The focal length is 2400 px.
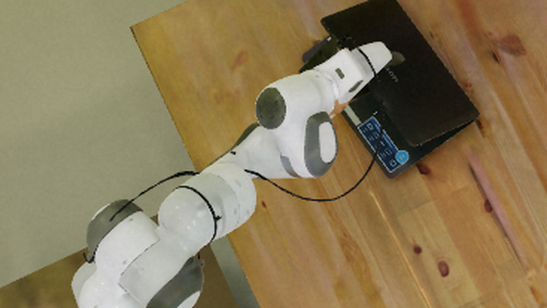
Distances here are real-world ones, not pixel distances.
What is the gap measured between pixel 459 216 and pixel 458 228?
23 mm

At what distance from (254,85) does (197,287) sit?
2.320 ft

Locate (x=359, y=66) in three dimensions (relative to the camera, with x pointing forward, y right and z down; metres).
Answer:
(4.161, 0.150, -0.153)

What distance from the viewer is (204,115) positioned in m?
4.498

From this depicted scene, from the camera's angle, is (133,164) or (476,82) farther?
(133,164)

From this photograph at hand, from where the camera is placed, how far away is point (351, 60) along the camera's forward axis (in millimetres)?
4158

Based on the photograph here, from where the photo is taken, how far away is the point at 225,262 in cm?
518.5

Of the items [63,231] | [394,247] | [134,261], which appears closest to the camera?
[134,261]

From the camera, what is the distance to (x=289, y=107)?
4074 mm

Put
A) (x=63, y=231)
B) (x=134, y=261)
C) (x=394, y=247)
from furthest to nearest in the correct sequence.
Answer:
(x=63, y=231)
(x=394, y=247)
(x=134, y=261)

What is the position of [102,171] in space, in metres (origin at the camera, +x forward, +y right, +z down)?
(5.248, -0.375, 0.039)

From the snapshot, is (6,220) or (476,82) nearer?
(476,82)

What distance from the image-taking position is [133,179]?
206.31 inches

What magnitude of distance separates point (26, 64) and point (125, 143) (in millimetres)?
289

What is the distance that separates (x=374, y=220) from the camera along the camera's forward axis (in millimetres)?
4433

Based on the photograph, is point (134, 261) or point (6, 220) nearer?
point (134, 261)

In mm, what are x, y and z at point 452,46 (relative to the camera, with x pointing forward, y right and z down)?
(4502, 336, -202)

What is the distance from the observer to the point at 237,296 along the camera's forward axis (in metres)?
5.166

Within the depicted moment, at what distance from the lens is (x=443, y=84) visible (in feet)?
14.533

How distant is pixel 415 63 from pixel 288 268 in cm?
44.6

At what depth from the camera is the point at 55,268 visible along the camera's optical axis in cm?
460.3

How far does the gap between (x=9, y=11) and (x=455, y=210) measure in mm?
1368

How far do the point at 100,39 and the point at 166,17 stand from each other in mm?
792
